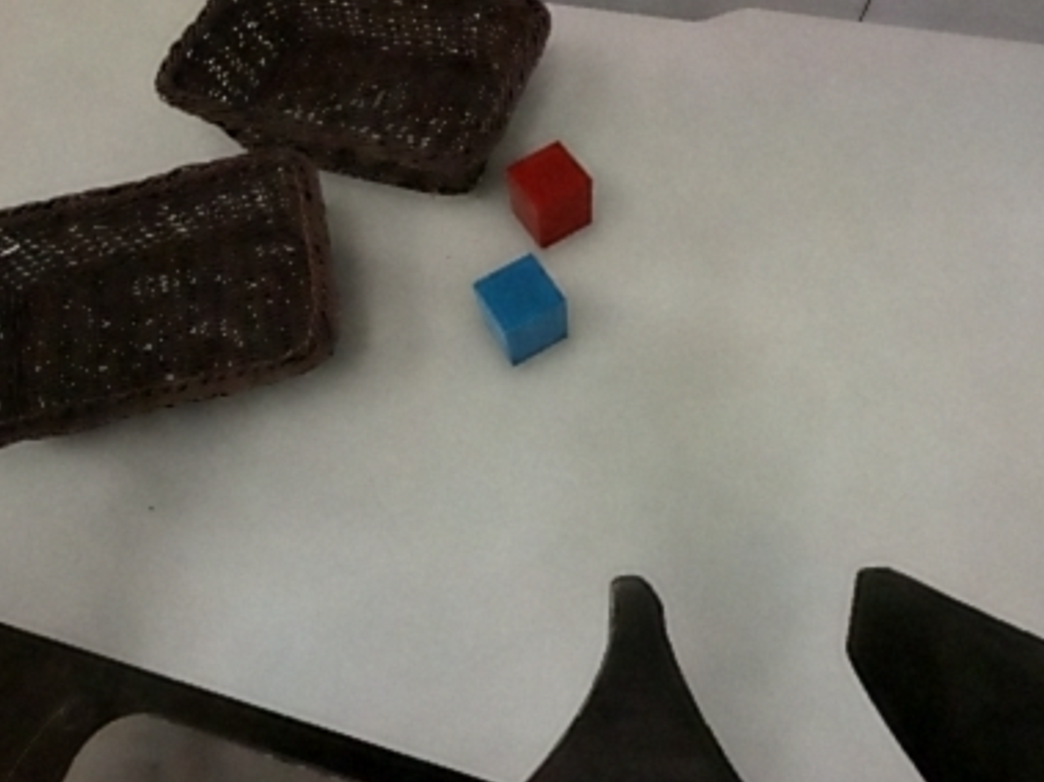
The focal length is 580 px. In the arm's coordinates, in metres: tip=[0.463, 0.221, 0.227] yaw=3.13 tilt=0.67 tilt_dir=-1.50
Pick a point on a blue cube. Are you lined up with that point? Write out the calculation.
Blue cube: at (522, 326)
Where the gripper would land, going straight down: (637, 636)
Offset right in the picture ≈ -0.069 m
Offset up in the picture ≈ 0.198 m
Picture right, in the arm's axes = (cos(yaw), sin(yaw)) = (cos(3.13), sin(3.13)) = (-1.000, 0.012)
Picture up, in the arm's axes = (-sin(yaw), cos(yaw)) = (-0.012, -1.000)
Move = offset right × picture right + offset up × picture up = -0.069 × (-1.000, 0.012) + 0.198 × (-0.012, -1.000) = (0.067, -0.199) m
Goal = tip + move = (0.463, 0.221) + (0.067, -0.199) = (0.530, 0.022) m
Distance to move = √(0.067² + (-0.199)²) = 0.210 m
Lined up (within 0.02 m)? 0.210 ≥ 0.02, so no
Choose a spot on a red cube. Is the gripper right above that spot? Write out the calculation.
Red cube: at (563, 188)
Where the gripper would land, going straight down: (637, 636)
Offset right in the picture ≈ -0.040 m
Offset up in the picture ≈ 0.317 m
Picture right, in the arm's axes = (cos(yaw), sin(yaw)) = (cos(3.13), sin(3.13)) = (-1.000, 0.012)
Picture up, in the arm's axes = (-sin(yaw), cos(yaw)) = (-0.012, -1.000)
Move = offset right × picture right + offset up × picture up = -0.040 × (-1.000, 0.012) + 0.317 × (-0.012, -1.000) = (0.036, -0.317) m
Goal = tip + move = (0.463, 0.221) + (0.036, -0.317) = (0.499, -0.096) m
Distance to move = √(0.036² + (-0.317)²) = 0.319 m
Lined up (within 0.02 m)? 0.319 ≥ 0.02, so no
